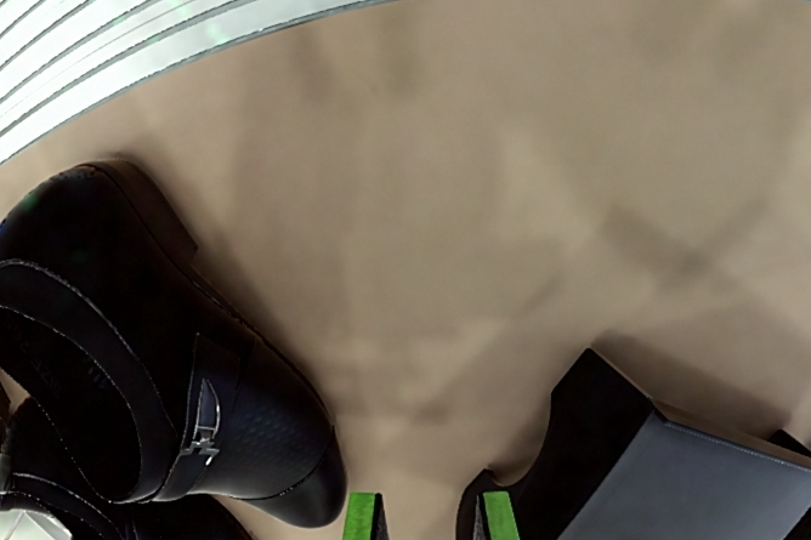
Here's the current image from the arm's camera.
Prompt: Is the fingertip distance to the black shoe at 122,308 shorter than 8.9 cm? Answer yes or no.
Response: no

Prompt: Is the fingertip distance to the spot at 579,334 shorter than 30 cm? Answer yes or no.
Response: yes

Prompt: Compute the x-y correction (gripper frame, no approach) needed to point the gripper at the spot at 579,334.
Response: right: 7.7 cm, up: 2.8 cm

